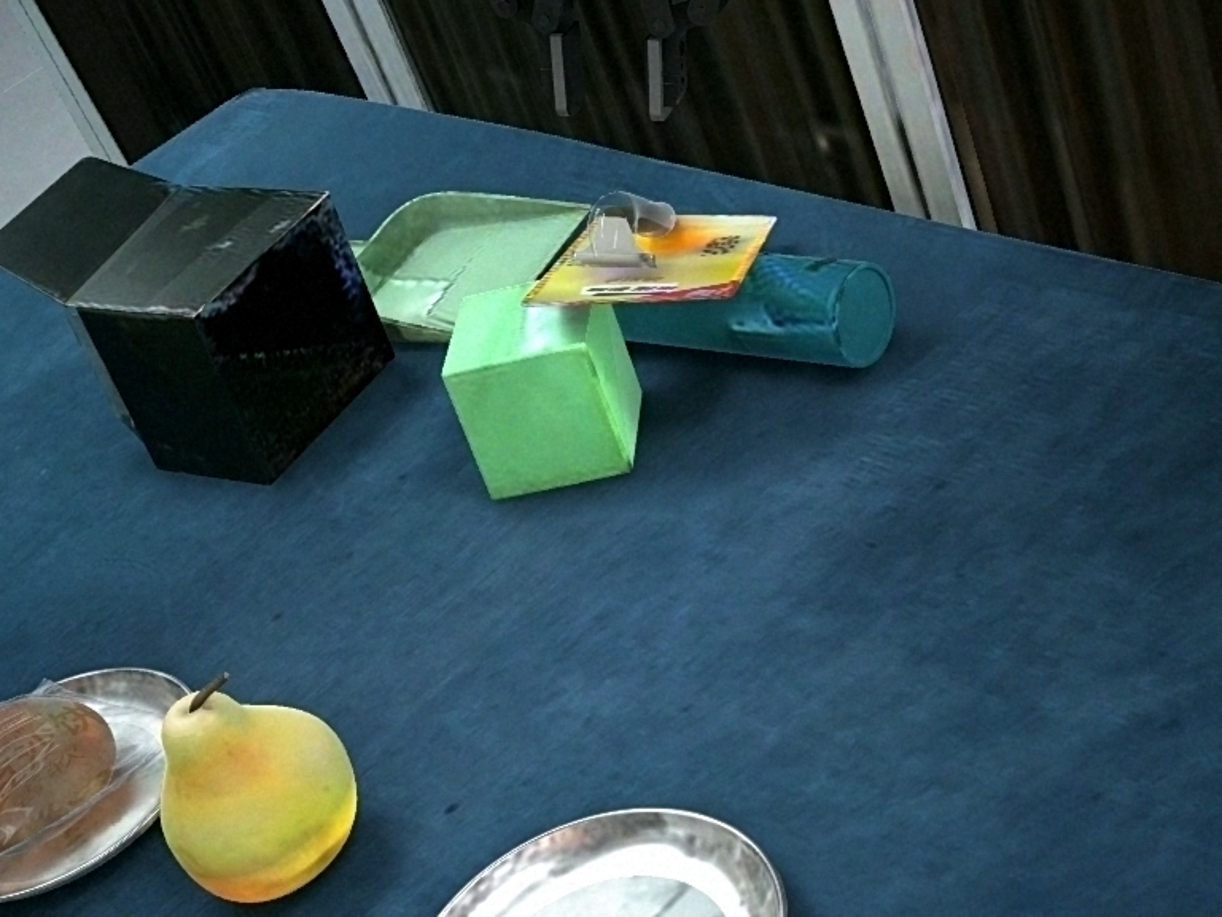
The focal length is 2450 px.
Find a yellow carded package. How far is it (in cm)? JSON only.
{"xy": [611, 252], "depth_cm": 107.8}
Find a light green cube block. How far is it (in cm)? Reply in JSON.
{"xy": [509, 390], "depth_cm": 107.6}
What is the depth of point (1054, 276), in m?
1.101
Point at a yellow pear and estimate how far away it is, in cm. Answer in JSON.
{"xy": [237, 841], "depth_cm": 90.1}
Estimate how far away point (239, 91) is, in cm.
188.4
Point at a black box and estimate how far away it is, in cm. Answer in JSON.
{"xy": [272, 328], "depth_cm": 117.8}
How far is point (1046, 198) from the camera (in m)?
1.302
